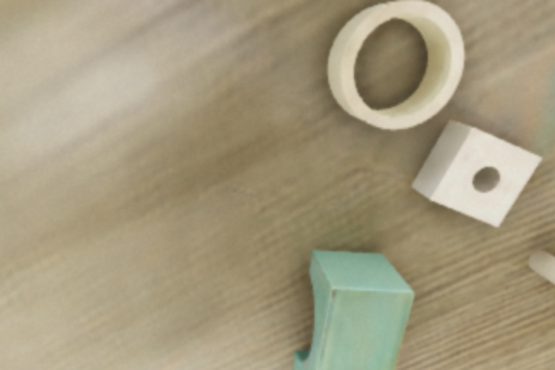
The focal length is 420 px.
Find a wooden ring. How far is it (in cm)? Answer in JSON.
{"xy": [341, 78], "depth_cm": 13.6}
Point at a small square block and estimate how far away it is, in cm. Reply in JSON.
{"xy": [449, 172], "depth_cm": 14.7}
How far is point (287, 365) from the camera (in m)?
0.188
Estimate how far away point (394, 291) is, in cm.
14.6
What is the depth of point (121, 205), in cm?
16.2
